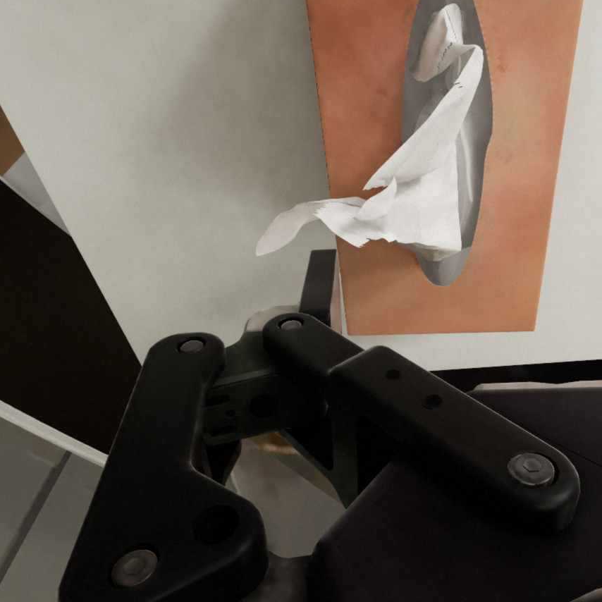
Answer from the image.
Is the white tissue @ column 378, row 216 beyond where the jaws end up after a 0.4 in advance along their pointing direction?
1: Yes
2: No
1
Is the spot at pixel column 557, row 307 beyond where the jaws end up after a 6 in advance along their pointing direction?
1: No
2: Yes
2
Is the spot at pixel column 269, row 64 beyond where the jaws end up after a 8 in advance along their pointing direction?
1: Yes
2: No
1
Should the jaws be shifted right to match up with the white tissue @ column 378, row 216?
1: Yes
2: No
2
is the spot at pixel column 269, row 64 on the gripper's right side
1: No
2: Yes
1
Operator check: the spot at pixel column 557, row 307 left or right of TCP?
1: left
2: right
2
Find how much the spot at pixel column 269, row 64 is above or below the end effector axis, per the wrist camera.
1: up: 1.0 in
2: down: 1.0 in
1
